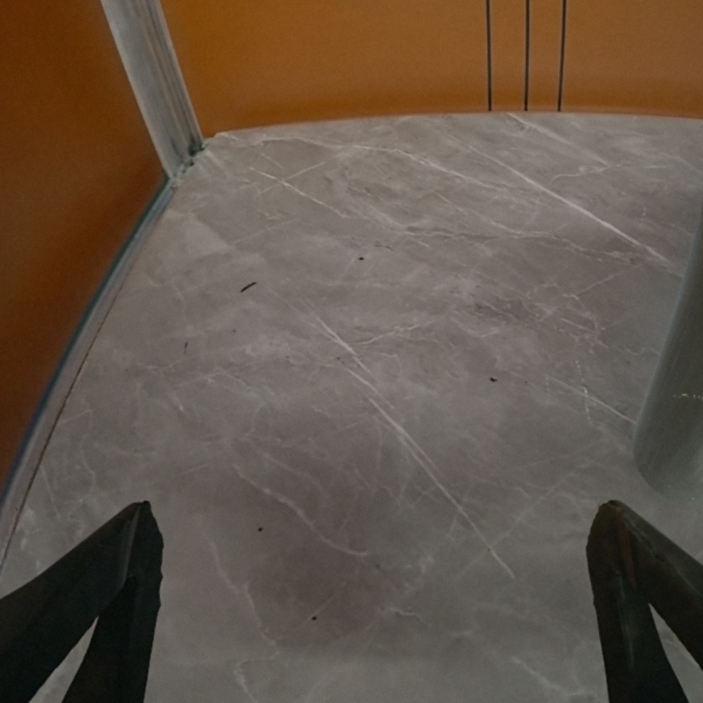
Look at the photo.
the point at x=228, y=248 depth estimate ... 0.37 meters
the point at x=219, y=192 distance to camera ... 0.42 meters
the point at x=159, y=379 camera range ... 0.30 meters
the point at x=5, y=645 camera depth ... 0.05 meters
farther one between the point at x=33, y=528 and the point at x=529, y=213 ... the point at x=529, y=213
